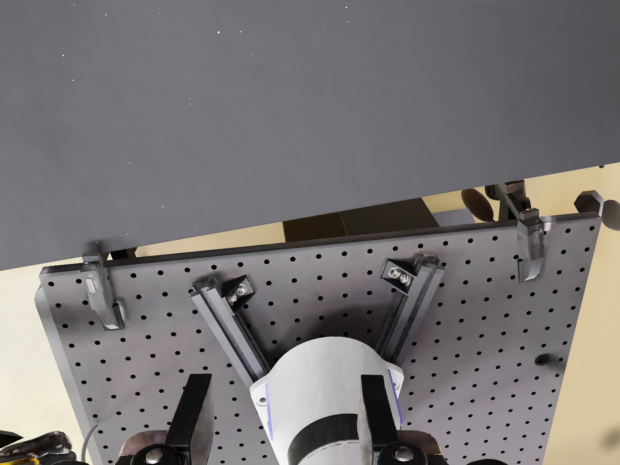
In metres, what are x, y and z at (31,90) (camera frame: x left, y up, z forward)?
(0.260, 0.132, 0.534)

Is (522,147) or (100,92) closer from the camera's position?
(100,92)

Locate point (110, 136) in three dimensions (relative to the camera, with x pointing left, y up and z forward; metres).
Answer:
(0.197, 0.095, 0.564)

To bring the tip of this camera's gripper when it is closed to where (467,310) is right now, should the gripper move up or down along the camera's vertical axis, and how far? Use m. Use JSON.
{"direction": "down", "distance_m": 0.045}

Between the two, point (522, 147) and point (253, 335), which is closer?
point (522, 147)

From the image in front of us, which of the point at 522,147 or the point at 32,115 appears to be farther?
the point at 522,147

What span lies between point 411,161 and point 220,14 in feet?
0.811

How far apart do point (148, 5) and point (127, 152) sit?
0.144 metres

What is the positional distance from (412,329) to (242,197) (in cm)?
26.4

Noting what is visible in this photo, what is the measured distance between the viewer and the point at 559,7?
0.558 m

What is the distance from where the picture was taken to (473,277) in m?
0.702

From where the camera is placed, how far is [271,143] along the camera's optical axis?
589 mm

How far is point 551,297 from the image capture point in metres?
0.733

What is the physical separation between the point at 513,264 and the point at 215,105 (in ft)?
1.321

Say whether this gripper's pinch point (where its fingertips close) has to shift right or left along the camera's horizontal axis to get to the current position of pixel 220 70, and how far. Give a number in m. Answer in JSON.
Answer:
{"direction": "left", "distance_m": 0.078}

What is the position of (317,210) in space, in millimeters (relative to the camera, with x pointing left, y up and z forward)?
(-8, 24, 634)

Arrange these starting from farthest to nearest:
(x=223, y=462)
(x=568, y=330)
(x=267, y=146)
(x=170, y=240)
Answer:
(x=223, y=462), (x=568, y=330), (x=170, y=240), (x=267, y=146)

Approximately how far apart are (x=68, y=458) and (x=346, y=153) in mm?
395

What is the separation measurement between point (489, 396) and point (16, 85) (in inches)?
27.66

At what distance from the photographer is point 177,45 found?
0.530 m

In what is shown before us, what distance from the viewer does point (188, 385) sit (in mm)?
175

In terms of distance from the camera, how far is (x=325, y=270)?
2.202 feet

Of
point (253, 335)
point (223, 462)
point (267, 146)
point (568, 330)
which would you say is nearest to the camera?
point (267, 146)

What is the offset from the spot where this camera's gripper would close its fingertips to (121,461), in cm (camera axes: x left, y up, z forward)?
(4.1, -0.5, -4.4)

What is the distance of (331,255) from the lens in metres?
0.662

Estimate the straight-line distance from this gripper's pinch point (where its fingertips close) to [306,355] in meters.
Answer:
0.472

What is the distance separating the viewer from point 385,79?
0.571m
